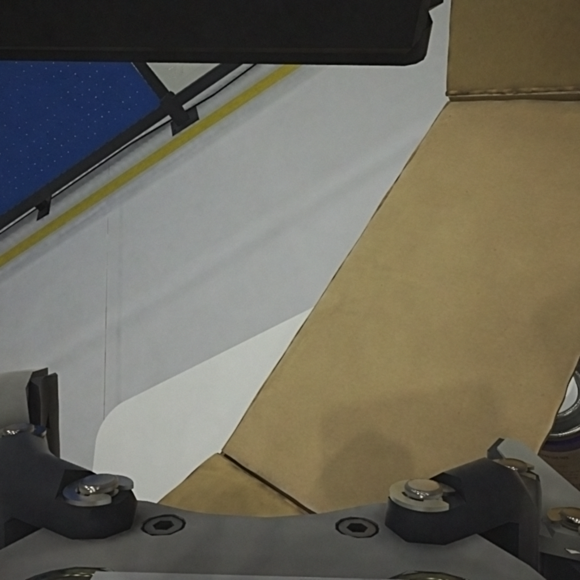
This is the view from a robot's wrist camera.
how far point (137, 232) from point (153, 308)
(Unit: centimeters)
44.4 centimeters
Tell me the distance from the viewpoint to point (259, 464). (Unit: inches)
9.3 inches
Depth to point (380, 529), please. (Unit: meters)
0.073 meters
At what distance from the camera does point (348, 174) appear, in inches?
62.3 inches
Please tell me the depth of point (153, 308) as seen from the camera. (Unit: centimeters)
166.8 centimeters
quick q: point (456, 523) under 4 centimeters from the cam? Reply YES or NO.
NO
